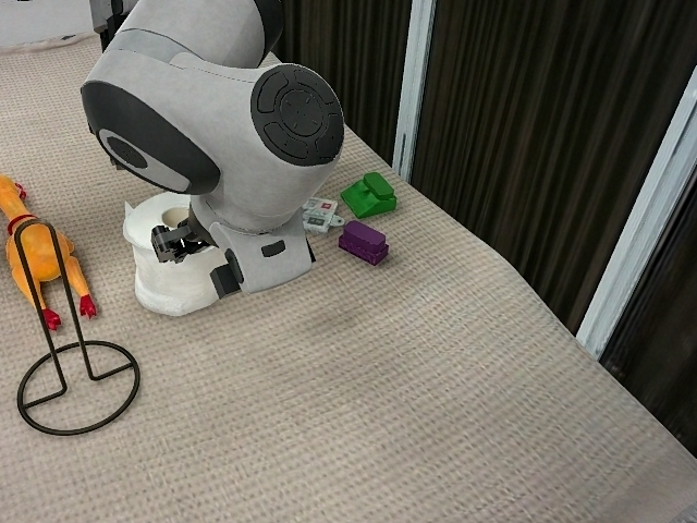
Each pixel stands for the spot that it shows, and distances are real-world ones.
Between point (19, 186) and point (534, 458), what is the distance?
80.3cm

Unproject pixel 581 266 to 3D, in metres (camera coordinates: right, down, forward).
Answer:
(0.409, 0.009, 1.150)

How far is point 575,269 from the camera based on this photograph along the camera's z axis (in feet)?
3.820

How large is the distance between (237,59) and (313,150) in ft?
0.327

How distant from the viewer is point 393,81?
1438 mm

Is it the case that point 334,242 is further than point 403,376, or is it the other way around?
point 334,242

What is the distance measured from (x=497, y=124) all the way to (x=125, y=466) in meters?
0.887

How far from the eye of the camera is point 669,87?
90.0 centimetres

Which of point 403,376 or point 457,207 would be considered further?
point 457,207

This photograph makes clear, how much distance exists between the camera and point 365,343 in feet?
2.621

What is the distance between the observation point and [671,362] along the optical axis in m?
1.096

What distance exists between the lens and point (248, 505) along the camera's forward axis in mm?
636

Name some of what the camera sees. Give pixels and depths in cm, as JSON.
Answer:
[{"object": "purple toy block", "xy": [356, 238], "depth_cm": 89.8}, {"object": "black paper towel holder", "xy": [104, 423], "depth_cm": 68.9}, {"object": "green toy block", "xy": [379, 197], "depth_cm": 97.7}]

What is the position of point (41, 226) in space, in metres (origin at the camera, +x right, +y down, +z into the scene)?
(-0.396, -0.046, 0.843)

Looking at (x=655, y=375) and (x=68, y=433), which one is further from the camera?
(x=655, y=375)

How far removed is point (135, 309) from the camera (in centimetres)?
81.8

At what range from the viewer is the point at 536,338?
2.697ft

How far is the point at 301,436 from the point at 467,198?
0.806 meters
